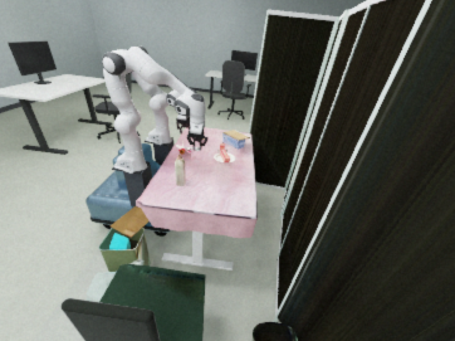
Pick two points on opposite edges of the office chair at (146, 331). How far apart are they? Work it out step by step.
True span ≈ 52.8 cm
Edges: (75, 328), (202, 334)
Apparent span = √((202 − 75)² + (334 − 328)²) = 127 px
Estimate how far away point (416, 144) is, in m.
0.600
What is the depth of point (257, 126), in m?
2.506
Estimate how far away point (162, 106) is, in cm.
174.8
